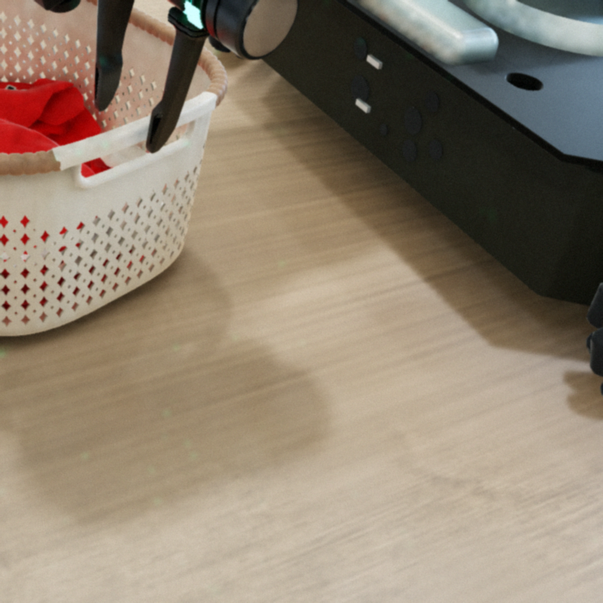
Input: Can you tell how far point [1, 169] is from the camera?
Output: About 51.0 centimeters
Input: the depth at point [315, 198]?
Output: About 81.0 centimeters
Input: Let me check the distance from point [195, 524] to point [210, 553].
Output: About 2.1 centimeters
Input: How distant is point [1, 169] from point [9, 258]?
Output: About 6.8 centimeters
Input: How far off is point [9, 258] from whoever took this picture?
Output: About 56.0 centimeters
Input: Please tell me the depth of point [210, 553] as seen from the camera.
Output: About 51.0 centimeters
Input: In three-dimensional space, how far apart are point [117, 301] and point [217, 597]?
Output: About 24.3 centimeters
Input: I need to know which of point [217, 597] and point [117, 301] is farther from the camera.
Output: Point [117, 301]
